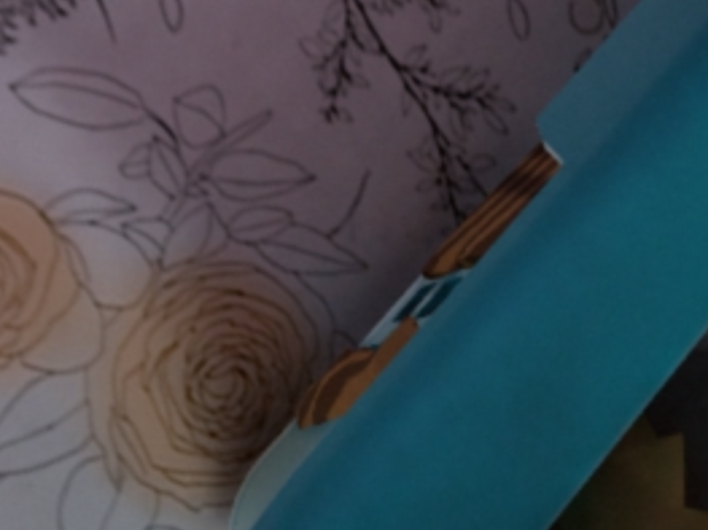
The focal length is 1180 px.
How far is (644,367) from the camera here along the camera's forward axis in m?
0.089

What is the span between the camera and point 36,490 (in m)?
0.173

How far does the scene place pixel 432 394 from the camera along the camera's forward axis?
0.083m

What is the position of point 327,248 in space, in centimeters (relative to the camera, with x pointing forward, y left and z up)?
(19.2, 0.5, 0.3)

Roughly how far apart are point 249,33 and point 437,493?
117mm

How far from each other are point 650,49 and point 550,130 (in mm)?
10

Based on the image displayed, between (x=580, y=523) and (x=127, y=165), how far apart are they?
3.66 inches

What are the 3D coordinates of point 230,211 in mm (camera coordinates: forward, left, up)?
(184, 20, 8)

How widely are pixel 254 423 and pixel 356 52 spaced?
6.2 cm

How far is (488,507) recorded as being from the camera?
84 millimetres

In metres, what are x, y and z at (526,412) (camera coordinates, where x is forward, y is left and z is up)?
(0.085, -0.012, -0.010)

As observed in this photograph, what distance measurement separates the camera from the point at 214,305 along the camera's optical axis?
0.184m

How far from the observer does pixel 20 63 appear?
0.552 ft

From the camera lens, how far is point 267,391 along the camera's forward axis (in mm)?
188

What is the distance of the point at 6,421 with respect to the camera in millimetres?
170

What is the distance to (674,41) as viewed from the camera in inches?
3.81
